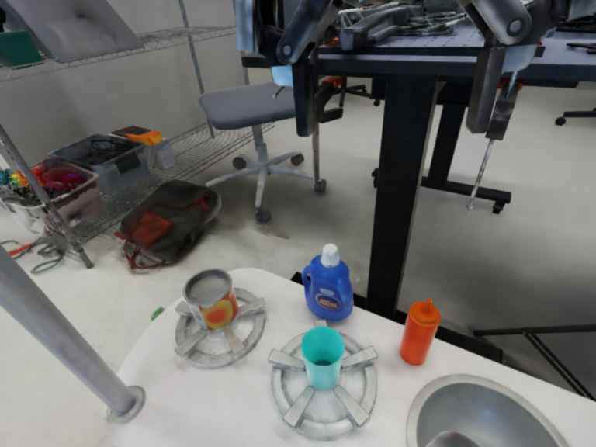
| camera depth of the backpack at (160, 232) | 1163 mm |
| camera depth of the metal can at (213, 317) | 408 mm |
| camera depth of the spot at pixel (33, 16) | 957 mm |
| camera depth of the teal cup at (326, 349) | 376 mm |
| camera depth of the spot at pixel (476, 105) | 149 mm |
